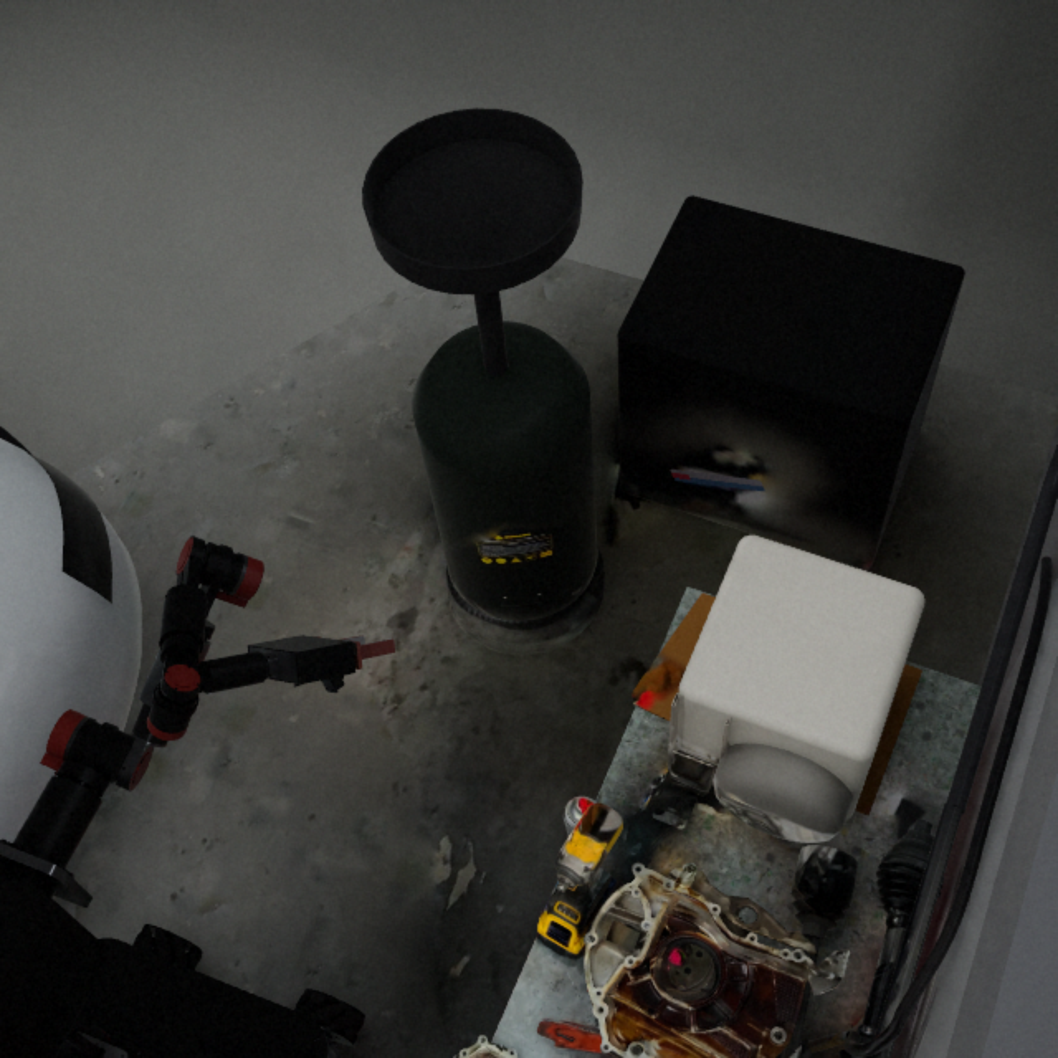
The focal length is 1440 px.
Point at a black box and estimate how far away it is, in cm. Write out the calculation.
Position in the image: (721, 328)
Edge pixels: (618, 333), (924, 421)
Size in the image = sqrt((924 - 618)^2 + (421 - 333)^2) = 318 px
Actual size ≈ 72.7 cm
Depth = focal length * actual size / size in the image = 1440 * 72.7 / 318 = 329.2 cm
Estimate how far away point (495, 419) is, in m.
2.933
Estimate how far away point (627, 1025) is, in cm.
218.2
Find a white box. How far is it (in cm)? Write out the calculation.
Position in the image: (779, 665)
Edge pixels: (742, 821), (829, 559)
Size in the image = sqrt((829 - 742)^2 + (821 - 559)^2) = 276 px
Actual size ≈ 45.4 cm
Depth = focal length * actual size / size in the image = 1440 * 45.4 / 276 = 236.9 cm
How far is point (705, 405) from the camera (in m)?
3.392
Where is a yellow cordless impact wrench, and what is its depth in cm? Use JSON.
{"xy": [576, 865], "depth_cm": 220.1}
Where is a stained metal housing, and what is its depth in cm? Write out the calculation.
Position in the image: (756, 1009)
Edge pixels: (583, 960), (848, 960)
Size in the image = 848 - 583 = 265 px
Actual size ≈ 40.3 cm
Depth = focal length * actual size / size in the image = 1440 * 40.3 / 265 = 219.0 cm
